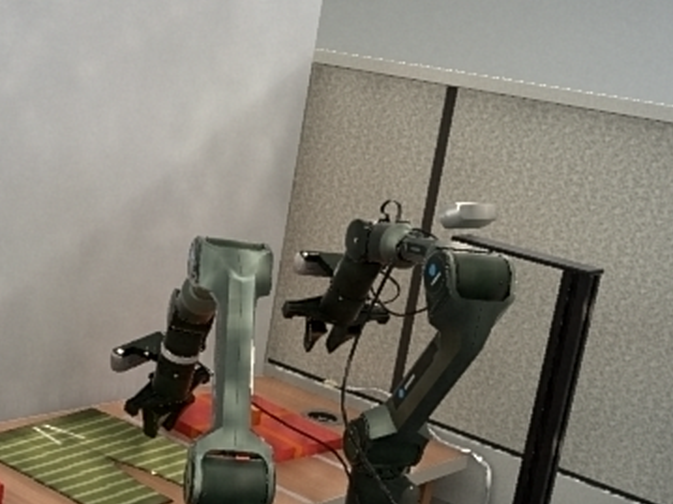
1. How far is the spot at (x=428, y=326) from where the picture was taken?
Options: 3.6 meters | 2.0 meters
2.0 meters
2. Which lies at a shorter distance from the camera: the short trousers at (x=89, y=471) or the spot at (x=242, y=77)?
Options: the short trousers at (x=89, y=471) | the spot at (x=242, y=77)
the short trousers at (x=89, y=471)
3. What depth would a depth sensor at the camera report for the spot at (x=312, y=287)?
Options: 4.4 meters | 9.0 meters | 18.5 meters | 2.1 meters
2.1 meters
